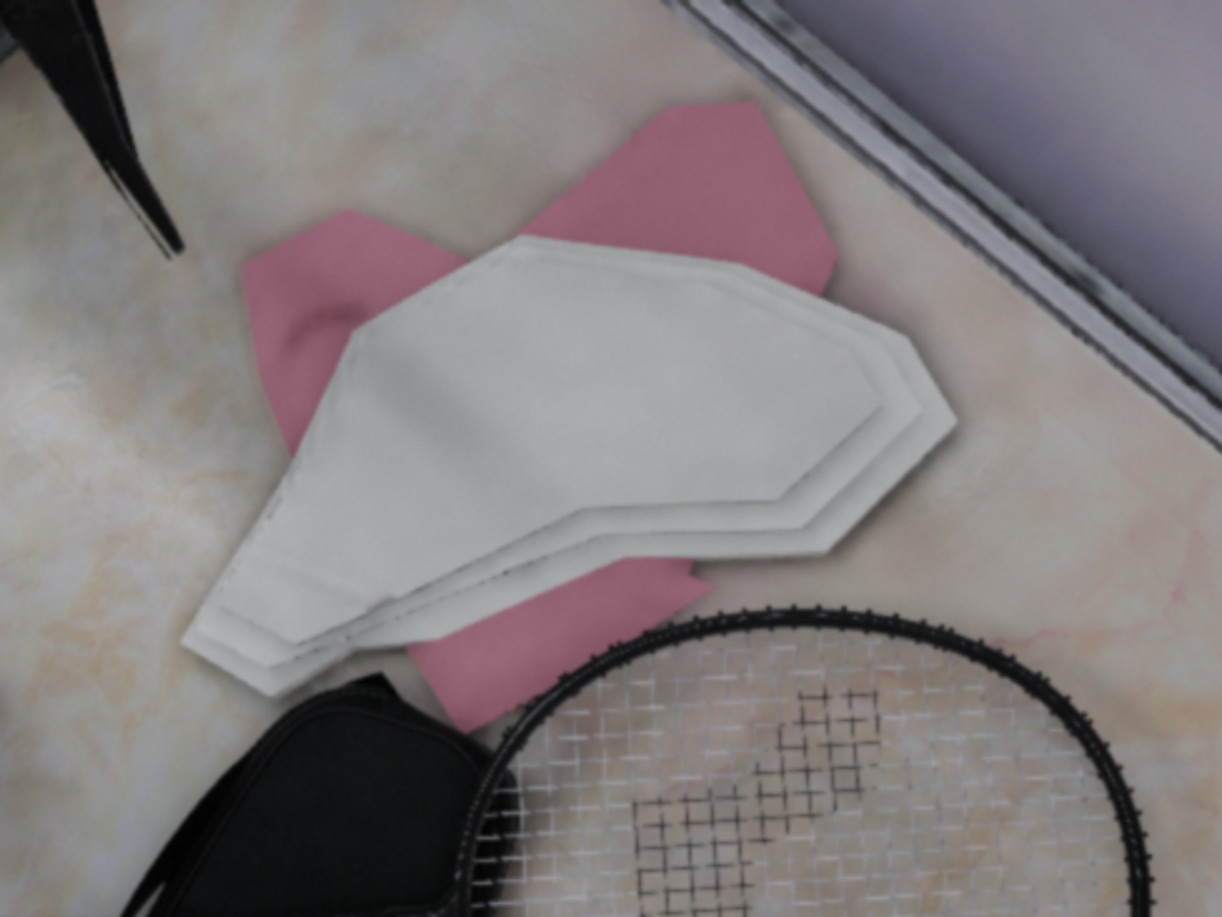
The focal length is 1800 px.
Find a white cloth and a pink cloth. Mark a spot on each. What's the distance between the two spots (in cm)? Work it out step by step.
White cloth: pixel (406, 472), depth ≈ 70.1 cm
Pink cloth: pixel (739, 194), depth ≈ 73.7 cm
Offset in the image plane ≈ 17.5 cm
Depth offset = 73.7 − 70.1 = 3.6 cm
Distance = √(offset in the image plane² + depth offset²) = √(17.5² + 3.6²) = 17.9 cm
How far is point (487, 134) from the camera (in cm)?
75.5
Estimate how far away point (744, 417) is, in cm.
69.9
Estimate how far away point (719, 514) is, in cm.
69.9
